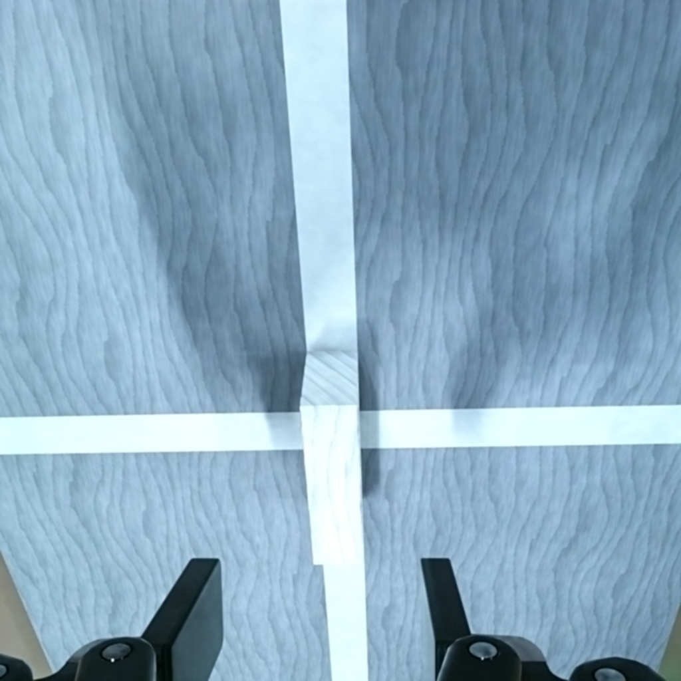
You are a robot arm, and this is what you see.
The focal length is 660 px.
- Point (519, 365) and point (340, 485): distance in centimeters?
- I get 6.0 centimeters.
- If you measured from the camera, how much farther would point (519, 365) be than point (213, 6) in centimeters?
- Estimated 4.4 centimeters.
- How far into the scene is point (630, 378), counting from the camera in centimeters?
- I'd say 18.5 centimeters.
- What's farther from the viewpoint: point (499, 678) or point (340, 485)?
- It would be point (340, 485).
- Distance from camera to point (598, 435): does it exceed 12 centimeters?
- Yes.
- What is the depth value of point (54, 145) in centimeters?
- 15.6 centimeters.
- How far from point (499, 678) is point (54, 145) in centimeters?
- Close to 14.5 centimeters.
